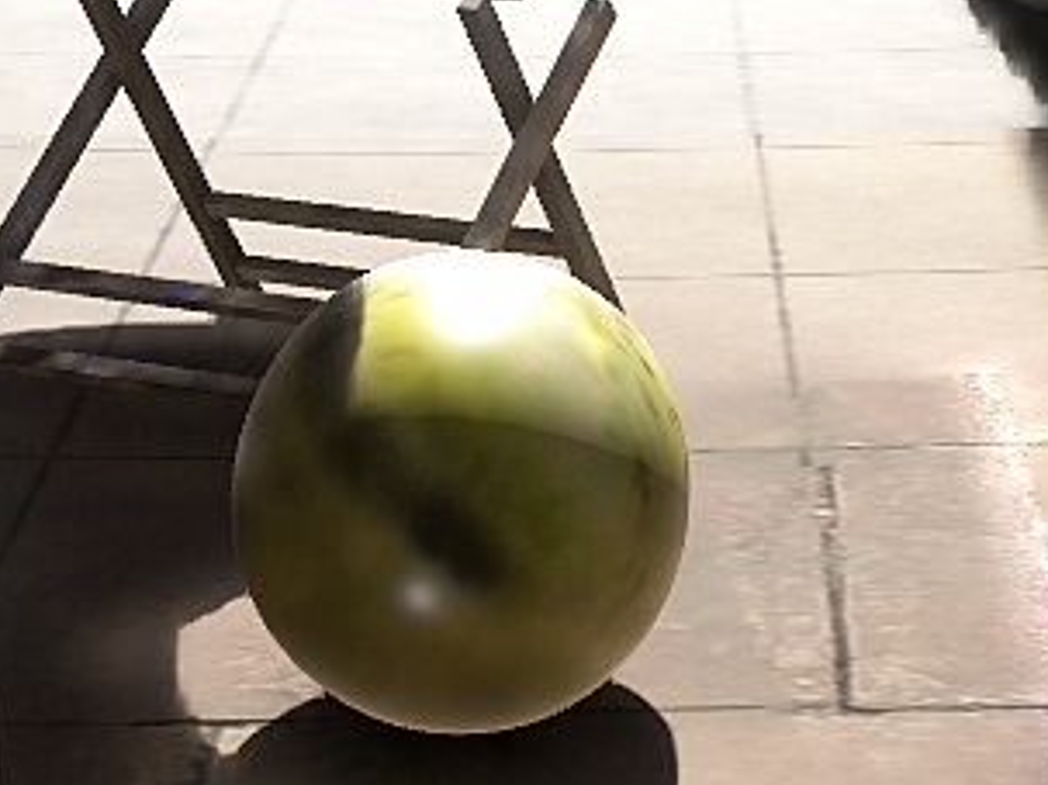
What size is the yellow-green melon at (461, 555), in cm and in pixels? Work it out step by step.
Actual size ≈ 25.3 cm
Opposite edges: (461, 253), (461, 732)
Apparent size = 732 - 253 = 479 px
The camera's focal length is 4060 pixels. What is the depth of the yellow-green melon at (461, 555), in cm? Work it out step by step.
Distance from the camera = focal length * actual size / apparent size = 4060 * 25.3 / 479 = 214.4 cm
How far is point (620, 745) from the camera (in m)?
2.145
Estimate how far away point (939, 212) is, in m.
3.378
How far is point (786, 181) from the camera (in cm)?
351.9
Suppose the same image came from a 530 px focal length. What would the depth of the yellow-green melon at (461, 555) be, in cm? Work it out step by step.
Distance from the camera = focal length * actual size / apparent size = 530 * 25.3 / 479 = 28.0 cm
